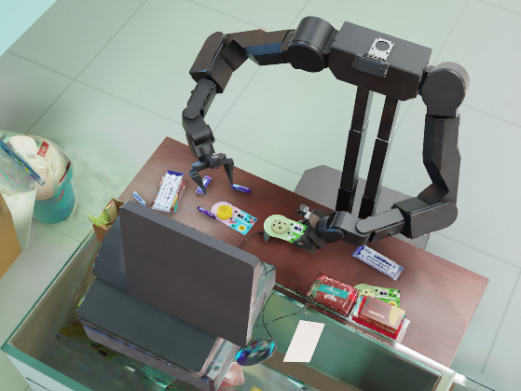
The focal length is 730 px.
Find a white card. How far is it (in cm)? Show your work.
Location: (310, 333)
Edges: (292, 338), (315, 347)
Size in the image = √((315 − 292)² + (347 − 338)²) = 25 px
Real size ≈ 6.9 cm
Distance = focal length × real size ÷ size in the image = 730 × 6.9 ÷ 25 = 201.5 cm
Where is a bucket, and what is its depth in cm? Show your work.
Location: (55, 160)
Edges: (33, 135), (63, 220)
Size in the image = √((63 − 33)² + (220 − 135)²) = 90 px
Real size ≈ 40.8 cm
Distance = focal length × real size ÷ size in the image = 730 × 40.8 ÷ 90 = 330.9 cm
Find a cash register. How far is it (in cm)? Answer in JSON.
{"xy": [214, 290], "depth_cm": 173.2}
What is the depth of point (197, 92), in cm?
221.9
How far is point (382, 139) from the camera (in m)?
2.41
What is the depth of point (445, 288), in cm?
232.8
